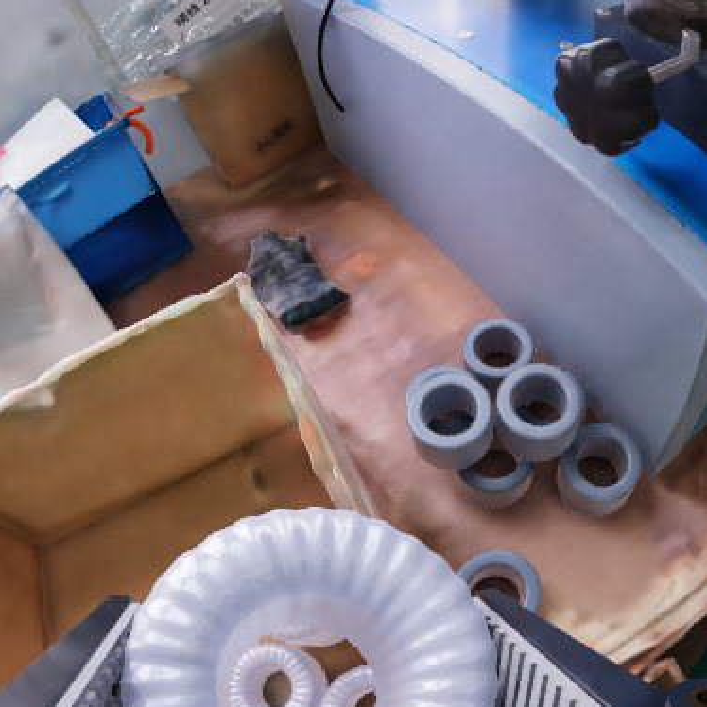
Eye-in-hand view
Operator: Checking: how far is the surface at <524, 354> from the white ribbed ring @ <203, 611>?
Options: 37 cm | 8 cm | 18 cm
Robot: 37 cm
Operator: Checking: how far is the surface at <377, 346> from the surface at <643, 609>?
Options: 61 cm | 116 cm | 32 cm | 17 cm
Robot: 32 cm
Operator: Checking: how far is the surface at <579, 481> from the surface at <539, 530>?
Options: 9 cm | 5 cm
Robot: 5 cm
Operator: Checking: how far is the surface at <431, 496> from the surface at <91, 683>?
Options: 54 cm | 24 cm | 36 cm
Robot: 36 cm
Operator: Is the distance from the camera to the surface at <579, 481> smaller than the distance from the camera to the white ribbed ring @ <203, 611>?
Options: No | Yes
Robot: No
